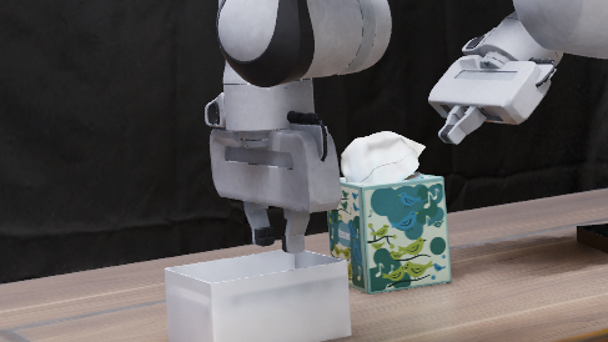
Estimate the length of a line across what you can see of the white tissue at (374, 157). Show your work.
Actual span ≈ 9.4 cm
Endpoints: (342, 157), (416, 157)
Span in pixels = 416 - 342 = 74 px
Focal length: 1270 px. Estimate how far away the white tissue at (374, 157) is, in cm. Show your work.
Distance from the camera = focal length × actual span / span in pixels = 1270 × 9.4 / 74 = 161.3 cm
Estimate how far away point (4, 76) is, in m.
1.68
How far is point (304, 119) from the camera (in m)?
1.19
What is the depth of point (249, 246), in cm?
188.0
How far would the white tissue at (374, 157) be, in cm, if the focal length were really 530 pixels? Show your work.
Distance from the camera = focal length × actual span / span in pixels = 530 × 9.4 / 74 = 67.3 cm
